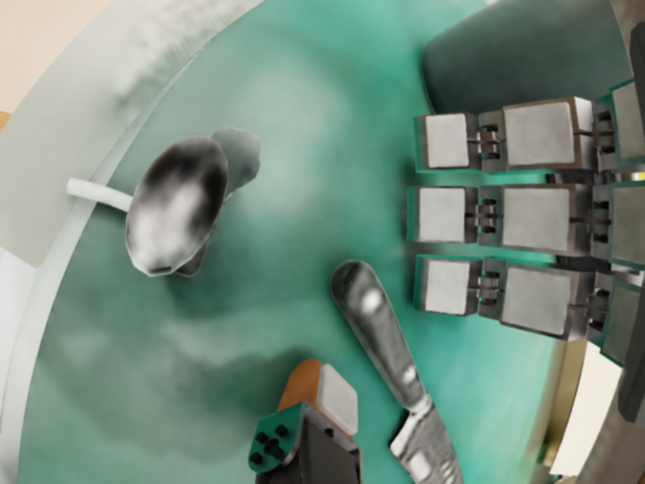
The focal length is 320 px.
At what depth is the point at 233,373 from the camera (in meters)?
0.12

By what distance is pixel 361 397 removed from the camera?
0.489 ft

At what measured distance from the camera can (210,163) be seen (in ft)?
0.21

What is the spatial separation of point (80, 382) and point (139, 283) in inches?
1.75

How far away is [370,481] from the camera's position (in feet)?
0.49

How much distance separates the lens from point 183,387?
10.4 centimetres

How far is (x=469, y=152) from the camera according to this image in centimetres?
13.9

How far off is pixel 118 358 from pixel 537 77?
237 millimetres

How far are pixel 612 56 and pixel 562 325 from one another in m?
0.14

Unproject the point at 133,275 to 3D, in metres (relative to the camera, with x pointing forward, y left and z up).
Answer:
(0.098, 0.066, -0.012)

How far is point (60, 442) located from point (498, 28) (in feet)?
0.96

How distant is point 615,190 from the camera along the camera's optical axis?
0.08 m

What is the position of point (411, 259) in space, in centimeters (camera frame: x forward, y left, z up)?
(17.5, -5.0, -1.0)

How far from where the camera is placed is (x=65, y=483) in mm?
69

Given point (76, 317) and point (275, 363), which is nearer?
point (76, 317)

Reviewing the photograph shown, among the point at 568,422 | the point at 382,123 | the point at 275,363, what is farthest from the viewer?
the point at 568,422

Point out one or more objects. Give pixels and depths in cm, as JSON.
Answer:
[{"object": "kitchen knife", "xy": [414, 449], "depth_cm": 16.4}]

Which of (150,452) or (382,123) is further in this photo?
(382,123)
